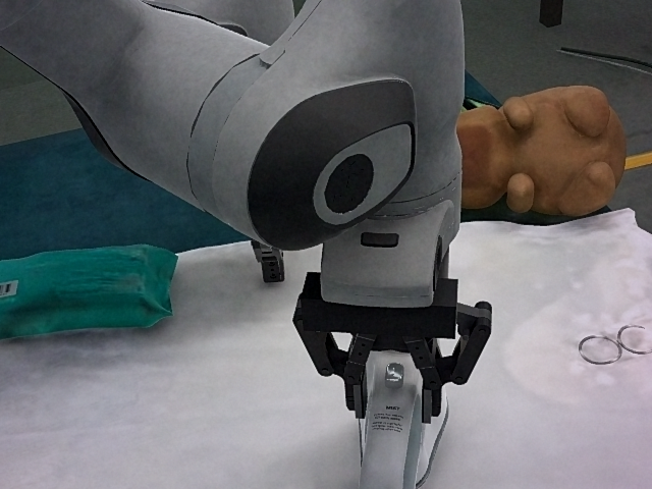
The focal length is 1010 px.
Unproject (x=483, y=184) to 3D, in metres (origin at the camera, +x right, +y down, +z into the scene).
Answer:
(0.164, -0.062, 1.047)

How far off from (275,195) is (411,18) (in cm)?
11.7

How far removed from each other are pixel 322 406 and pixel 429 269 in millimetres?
350

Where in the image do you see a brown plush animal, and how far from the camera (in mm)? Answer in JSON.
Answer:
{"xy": [560, 164], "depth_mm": 1036}

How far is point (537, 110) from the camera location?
1.055 metres

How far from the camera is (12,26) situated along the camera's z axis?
46.4 centimetres

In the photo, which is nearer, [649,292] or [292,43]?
[292,43]

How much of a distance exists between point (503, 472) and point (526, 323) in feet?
0.606

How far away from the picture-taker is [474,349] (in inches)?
26.67

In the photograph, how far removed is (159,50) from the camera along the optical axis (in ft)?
1.743

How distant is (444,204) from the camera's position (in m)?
0.587

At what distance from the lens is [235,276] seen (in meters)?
1.037

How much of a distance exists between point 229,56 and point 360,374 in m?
0.279

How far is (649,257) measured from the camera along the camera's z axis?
3.323ft

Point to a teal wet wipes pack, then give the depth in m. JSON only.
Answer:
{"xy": [125, 303], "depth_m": 0.957}

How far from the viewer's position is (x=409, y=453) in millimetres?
735

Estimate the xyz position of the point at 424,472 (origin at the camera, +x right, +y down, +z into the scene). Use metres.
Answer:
(0.074, 0.172, 0.761)

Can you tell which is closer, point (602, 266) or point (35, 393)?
point (35, 393)

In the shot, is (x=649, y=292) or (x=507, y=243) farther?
(x=507, y=243)
